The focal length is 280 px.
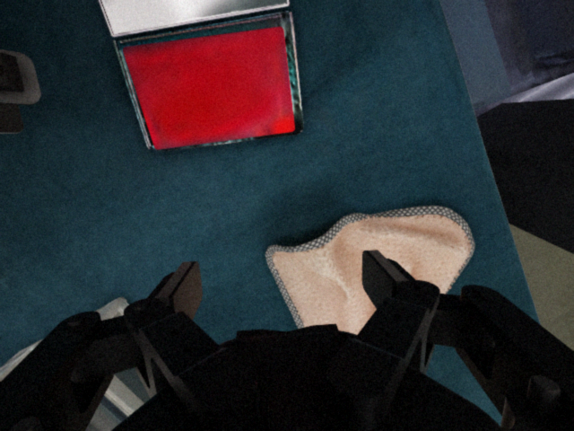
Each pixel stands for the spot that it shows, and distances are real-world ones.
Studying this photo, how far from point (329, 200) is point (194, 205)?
122mm

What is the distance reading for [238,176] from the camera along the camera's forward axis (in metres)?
0.241

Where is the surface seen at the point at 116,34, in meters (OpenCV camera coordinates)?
(-0.120, -0.127, 0.195)

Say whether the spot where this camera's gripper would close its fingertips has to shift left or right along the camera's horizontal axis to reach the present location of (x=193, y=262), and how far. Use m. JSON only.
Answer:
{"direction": "left", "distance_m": 0.043}

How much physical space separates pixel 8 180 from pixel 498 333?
347 millimetres

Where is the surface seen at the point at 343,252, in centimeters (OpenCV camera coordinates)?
(4.9, 3.3, 24.3)

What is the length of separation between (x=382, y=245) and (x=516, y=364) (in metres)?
0.173

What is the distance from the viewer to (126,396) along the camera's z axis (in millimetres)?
236

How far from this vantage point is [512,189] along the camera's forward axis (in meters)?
0.405

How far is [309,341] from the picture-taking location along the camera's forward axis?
0.257 feet

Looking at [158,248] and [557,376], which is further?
[158,248]

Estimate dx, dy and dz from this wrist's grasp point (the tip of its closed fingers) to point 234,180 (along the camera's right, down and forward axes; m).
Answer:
(-0.043, -0.060, 0.090)

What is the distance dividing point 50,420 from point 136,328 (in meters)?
0.026

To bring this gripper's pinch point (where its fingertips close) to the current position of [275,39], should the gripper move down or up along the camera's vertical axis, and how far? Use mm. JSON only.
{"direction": "up", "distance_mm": 155}

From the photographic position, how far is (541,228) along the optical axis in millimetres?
389

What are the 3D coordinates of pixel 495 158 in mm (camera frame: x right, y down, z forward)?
(305, -83, 405)

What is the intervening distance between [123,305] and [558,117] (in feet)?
1.942

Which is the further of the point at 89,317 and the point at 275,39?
the point at 275,39

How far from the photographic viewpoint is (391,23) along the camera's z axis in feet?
0.672

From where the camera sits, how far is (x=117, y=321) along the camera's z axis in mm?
99

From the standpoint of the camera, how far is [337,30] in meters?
0.206

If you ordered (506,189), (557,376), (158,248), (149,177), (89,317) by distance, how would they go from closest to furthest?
(557,376) → (89,317) → (149,177) → (158,248) → (506,189)

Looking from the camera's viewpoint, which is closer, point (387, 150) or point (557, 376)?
point (557, 376)

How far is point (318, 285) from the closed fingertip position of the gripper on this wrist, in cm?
11.1

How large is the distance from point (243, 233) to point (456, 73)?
0.220 metres

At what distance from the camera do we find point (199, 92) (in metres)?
0.211

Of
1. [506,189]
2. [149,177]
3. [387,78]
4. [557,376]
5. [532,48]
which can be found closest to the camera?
[557,376]
